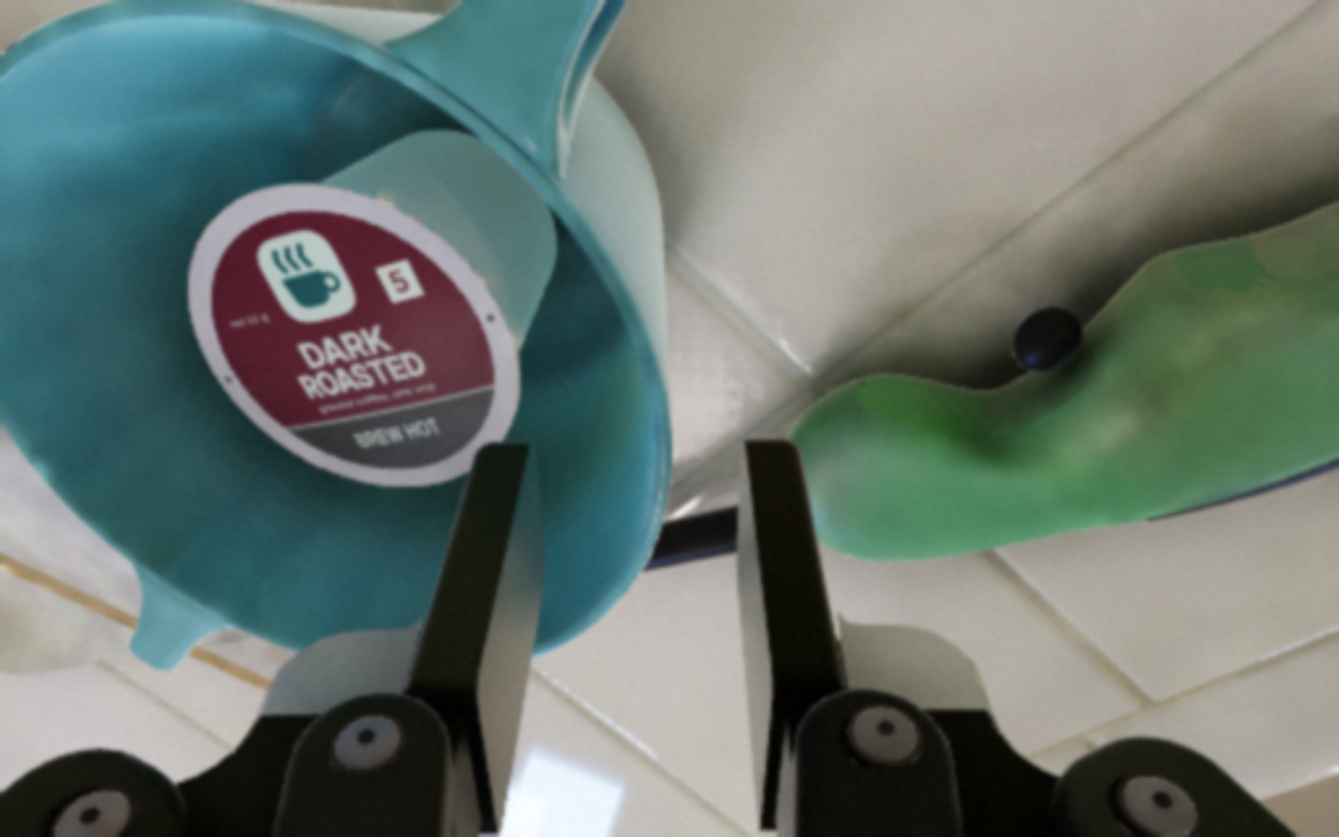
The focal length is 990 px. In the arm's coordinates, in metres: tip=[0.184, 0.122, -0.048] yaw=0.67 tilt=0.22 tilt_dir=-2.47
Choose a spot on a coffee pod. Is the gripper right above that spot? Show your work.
Coffee pod: at (338, 336)
Where the gripper would land: (651, 476)
Error right in the image ≈ -0.048 m
Error up in the image ≈ 0.007 m
Image right, in the arm's axes = (cos(yaw), sin(yaw)) = (cos(0.67), sin(0.67)) = (0.784, 0.621)
Image up, in the arm's axes = (-sin(yaw), cos(yaw)) = (-0.621, 0.784)
Move = error right × image right + error up × image up = -0.048 × (0.784, 0.621) + 0.007 × (-0.621, 0.784) = (-0.042, -0.024) m
Goal = tip + move = (0.184, 0.122) + (-0.042, -0.024) = (0.142, 0.098) m
Length of the move = √((-0.042)² + (-0.024)²) = 0.048 m
Lined up (within 0.02 m)? 0.048 ≥ 0.02, so no
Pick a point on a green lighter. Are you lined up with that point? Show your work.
Green lighter: at (890, 464)
Where the gripper would land: (651, 476)
Error right in the image ≈ 0.031 m
Error up in the image ≈ -0.026 m
Image right, in the arm's axes = (cos(yaw), sin(yaw)) = (cos(0.67), sin(0.67)) = (0.784, 0.621)
Image up, in the arm's axes = (-sin(yaw), cos(yaw)) = (-0.621, 0.784)
Move = error right × image right + error up × image up = 0.031 × (0.784, 0.621) + (-0.026) × (-0.621, 0.784) = (0.040, -0.001) m
Goal = tip + move = (0.184, 0.122) + (0.040, -0.001) = (0.224, 0.121) m
Length of the move = √(0.040² + (-0.001)²) = 0.040 m
Lined up (within 0.02 m)? 0.040 ≥ 0.02, so no
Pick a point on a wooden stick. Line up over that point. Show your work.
Wooden stick: at (19, 568)
Where the gripper would land: (651, 476)
Error right in the image ≈ -0.157 m
Error up in the image ≈ -0.079 m
Image right, in the arm's axes = (cos(yaw), sin(yaw)) = (cos(0.67), sin(0.67)) = (0.784, 0.621)
Image up, in the arm's axes = (-sin(yaw), cos(yaw)) = (-0.621, 0.784)
Move = error right × image right + error up × image up = -0.157 × (0.784, 0.621) + (-0.079) × (-0.621, 0.784) = (-0.074, -0.159) m
Goal = tip + move = (0.184, 0.122) + (-0.074, -0.159) = (0.110, -0.037) m
Length of the move = √((-0.074)² + (-0.159)²) = 0.175 m
Lined up before moving (within 0.02 m)? 0.175 ≥ 0.02, so no
